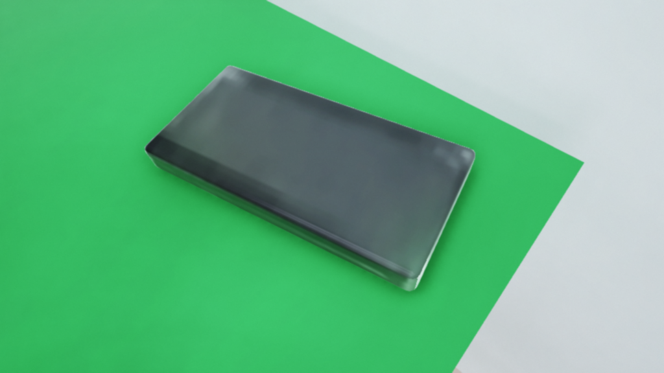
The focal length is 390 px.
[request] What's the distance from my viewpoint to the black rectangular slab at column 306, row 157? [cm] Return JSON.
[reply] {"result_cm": 20.4}
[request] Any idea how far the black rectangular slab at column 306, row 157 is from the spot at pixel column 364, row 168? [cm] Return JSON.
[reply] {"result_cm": 3.1}
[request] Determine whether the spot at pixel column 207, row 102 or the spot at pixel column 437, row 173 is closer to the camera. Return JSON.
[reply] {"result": "spot at pixel column 437, row 173"}
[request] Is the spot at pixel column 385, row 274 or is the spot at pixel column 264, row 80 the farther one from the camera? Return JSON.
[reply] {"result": "spot at pixel column 264, row 80"}
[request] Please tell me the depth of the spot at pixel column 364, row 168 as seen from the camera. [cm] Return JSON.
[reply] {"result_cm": 19.7}
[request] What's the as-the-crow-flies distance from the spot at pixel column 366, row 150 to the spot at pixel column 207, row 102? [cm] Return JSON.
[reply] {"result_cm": 10.1}
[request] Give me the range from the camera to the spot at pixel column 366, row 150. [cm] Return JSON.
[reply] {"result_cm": 20.4}
